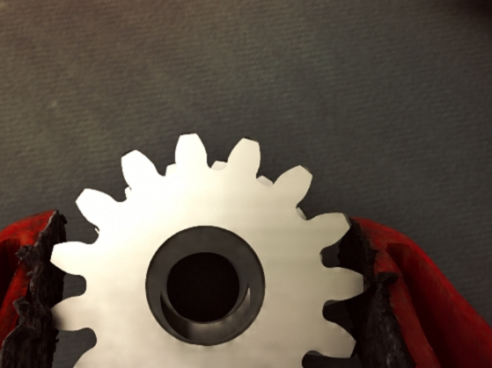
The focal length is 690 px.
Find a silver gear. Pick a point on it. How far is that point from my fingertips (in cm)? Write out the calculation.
Where the fingertips would meet: pixel (205, 253), depth ≈ 11.1 cm
Silver gear: pixel (260, 233), depth ≈ 9.2 cm
Forward = object depth - fingertip depth = 9.2 - 11.1 = -1.9 cm
Right of the fingertips ≈ 0.7 cm
Down from the fingertips ≈ -0.5 cm
Distance = sqrt(forward^2 + right^2 + down^2) = sqrt((-1.9)^2 + 0.7^2 + (-0.5)^2) = 2.1 cm
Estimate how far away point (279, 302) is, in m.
0.090
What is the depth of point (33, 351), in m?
0.081
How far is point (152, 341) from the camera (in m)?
0.089
